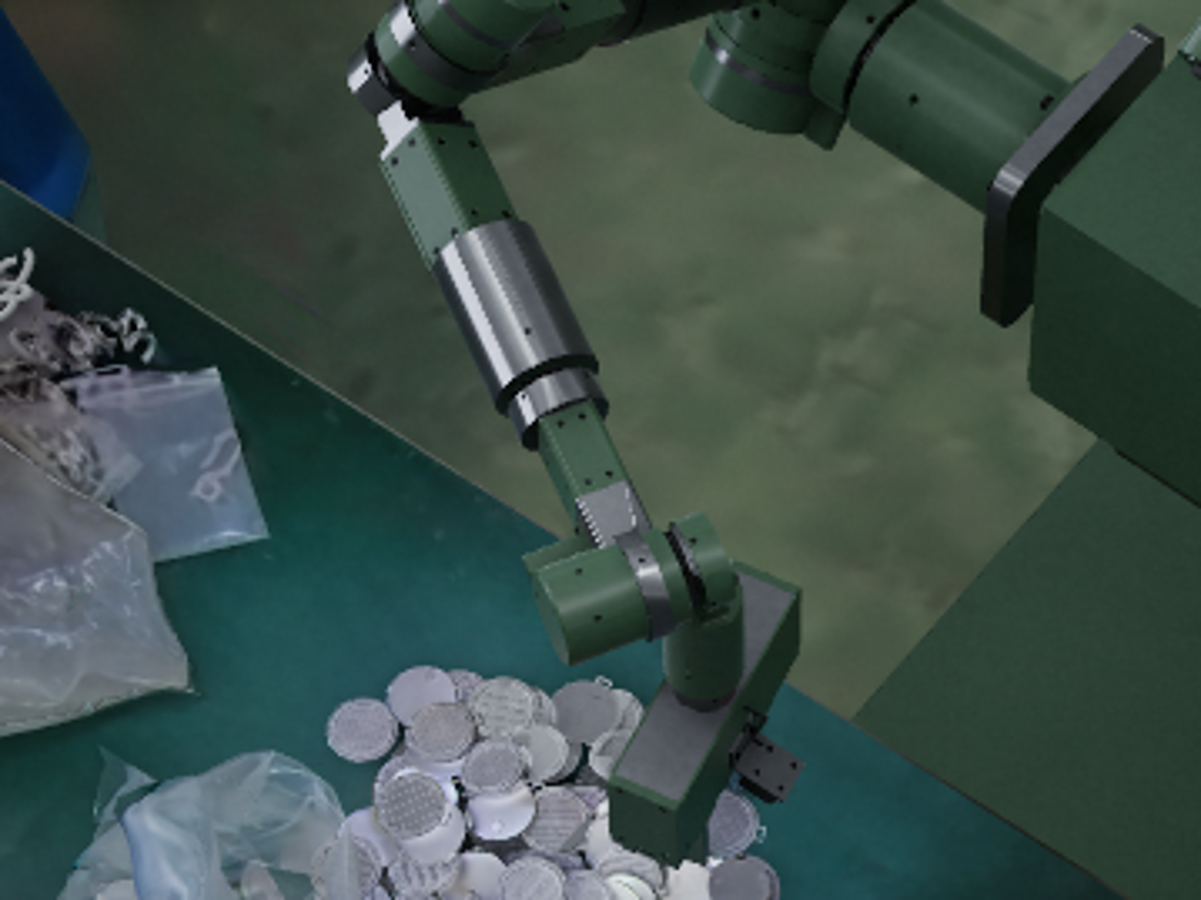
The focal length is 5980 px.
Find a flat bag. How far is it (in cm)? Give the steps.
Location: (205, 490)
Endpoints: (104, 477), (237, 436)
Apparent size = √((237 - 104)² + (477 - 436)²) = 139 px
Actual size ≈ 8.3 cm
Distance = focal length · actual size / apparent size = 5980 · 8.3 / 139 = 357.1 cm
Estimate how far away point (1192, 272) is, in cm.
336.9
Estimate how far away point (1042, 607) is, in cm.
411.5
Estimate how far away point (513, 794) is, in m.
3.443
